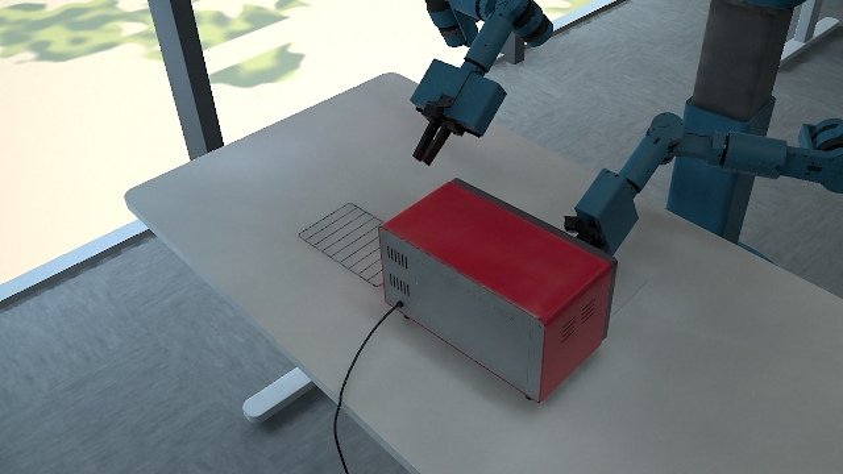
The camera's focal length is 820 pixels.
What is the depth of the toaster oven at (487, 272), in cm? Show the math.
True size ≈ 38.1 cm
Opposite edges: (397, 213), (599, 346)
Size in the image = √((599 − 397)² + (346 − 213)²) = 242 px
Depth = focal length × true size ÷ size in the image = 820 × 38.1 ÷ 242 = 129.1 cm
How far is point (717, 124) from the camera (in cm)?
166.7
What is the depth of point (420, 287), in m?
1.304
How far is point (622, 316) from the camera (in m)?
1.401
